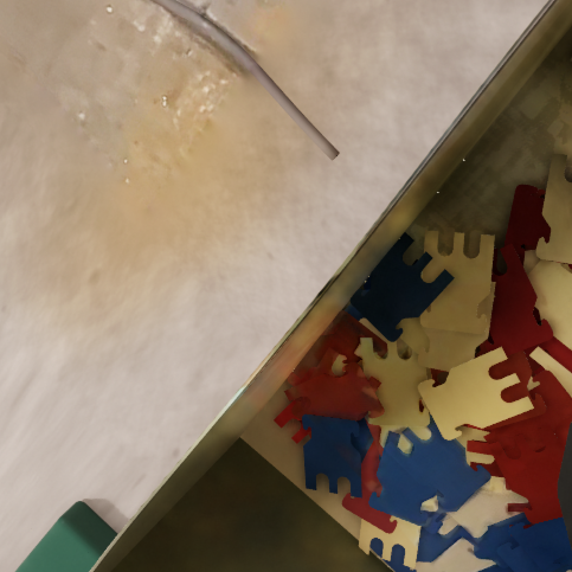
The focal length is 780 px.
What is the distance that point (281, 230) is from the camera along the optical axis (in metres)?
0.753

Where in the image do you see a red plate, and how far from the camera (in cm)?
[323, 389], 69.6 cm

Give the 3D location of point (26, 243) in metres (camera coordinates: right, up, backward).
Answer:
(-0.290, 0.048, -0.873)

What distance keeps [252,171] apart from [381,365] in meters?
0.222

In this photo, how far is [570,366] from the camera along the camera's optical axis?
2.021 ft

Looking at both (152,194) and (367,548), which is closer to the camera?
(367,548)

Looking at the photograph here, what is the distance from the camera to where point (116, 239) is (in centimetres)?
82.7

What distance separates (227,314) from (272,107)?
21.8 cm

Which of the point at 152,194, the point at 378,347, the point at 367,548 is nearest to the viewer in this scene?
the point at 378,347

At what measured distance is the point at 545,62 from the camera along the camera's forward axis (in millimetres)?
581

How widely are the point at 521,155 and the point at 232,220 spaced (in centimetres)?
28.8

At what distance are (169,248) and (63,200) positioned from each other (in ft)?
0.434

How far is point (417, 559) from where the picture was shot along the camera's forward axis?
0.719m

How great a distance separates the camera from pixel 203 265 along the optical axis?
79.8 cm

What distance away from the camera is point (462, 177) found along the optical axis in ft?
2.036

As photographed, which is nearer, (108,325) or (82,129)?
(82,129)

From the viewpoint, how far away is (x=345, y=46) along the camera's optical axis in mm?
673

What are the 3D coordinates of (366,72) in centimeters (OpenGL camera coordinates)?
(6.9, 18.3, -67.4)
